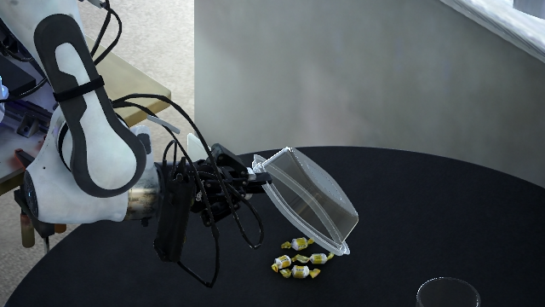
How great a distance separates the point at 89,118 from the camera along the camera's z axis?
222.8cm

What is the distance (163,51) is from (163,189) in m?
1.975

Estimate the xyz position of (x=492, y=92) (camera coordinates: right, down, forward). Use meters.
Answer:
(0.391, -0.108, 3.047)

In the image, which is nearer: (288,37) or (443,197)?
(443,197)

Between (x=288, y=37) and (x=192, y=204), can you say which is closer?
(x=192, y=204)

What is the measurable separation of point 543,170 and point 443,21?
1.054 ft

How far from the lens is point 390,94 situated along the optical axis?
328.1cm

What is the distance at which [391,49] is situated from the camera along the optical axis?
10.577 feet

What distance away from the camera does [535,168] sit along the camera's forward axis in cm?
304.0

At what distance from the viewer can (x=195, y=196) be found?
2.427 metres

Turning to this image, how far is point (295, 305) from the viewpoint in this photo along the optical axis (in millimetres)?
2539

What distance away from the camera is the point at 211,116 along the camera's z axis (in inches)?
150.48

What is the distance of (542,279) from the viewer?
2.603 m

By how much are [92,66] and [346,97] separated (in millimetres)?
1240

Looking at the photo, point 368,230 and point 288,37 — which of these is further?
point 288,37

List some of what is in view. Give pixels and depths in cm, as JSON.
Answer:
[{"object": "wrapped candy", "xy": [303, 259], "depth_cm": 261.2}, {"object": "clear plastic container", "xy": [317, 195], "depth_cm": 247.0}]

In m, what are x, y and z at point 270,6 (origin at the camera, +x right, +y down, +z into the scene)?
(-0.004, -0.298, 3.474)

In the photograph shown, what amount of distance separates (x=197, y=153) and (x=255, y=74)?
36.0 centimetres
